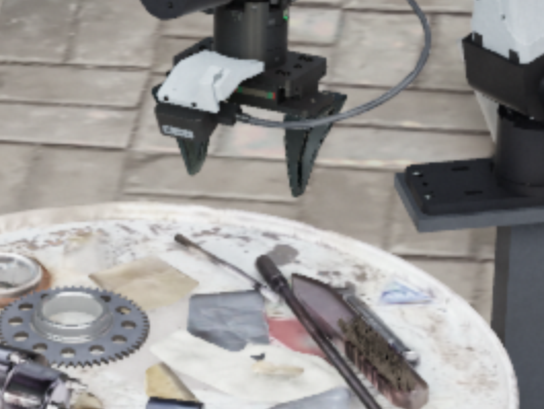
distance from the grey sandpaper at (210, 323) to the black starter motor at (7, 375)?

~0.22m

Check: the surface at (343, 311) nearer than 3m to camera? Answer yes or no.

no

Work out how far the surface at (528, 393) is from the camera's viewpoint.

~4.59m

